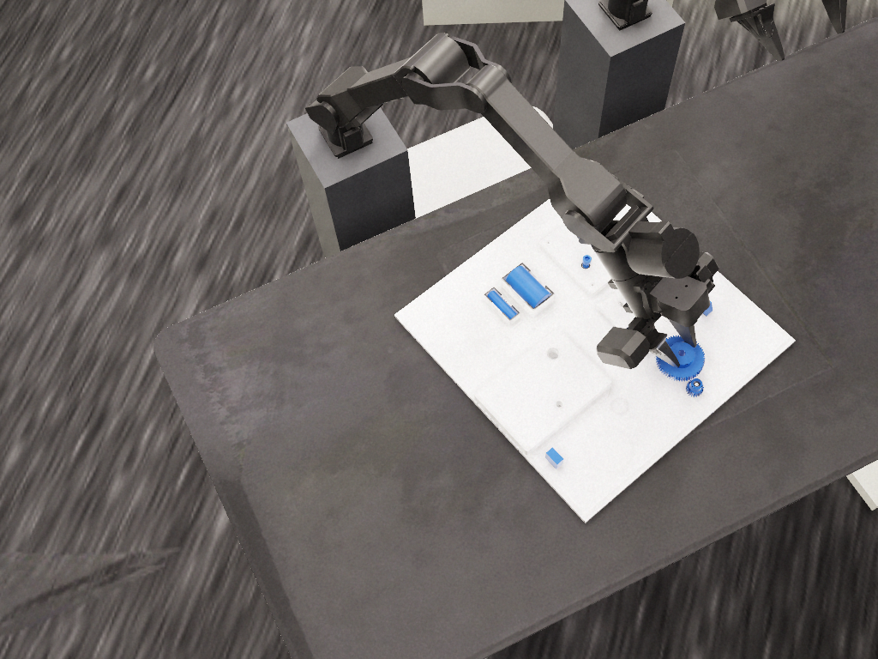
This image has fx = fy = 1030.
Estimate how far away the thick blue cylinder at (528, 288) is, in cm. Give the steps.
Physical span: about 6.0 cm
Edges: (511, 271), (542, 301)
Apparent span = sqrt((542 - 511)^2 + (301 - 271)^2) = 43 px
Distance = focal length * physical span / apparent span = 1030 * 6.0 / 43 = 143.7 cm
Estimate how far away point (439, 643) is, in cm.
122.8
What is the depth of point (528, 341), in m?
1.393
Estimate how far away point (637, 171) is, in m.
1.516
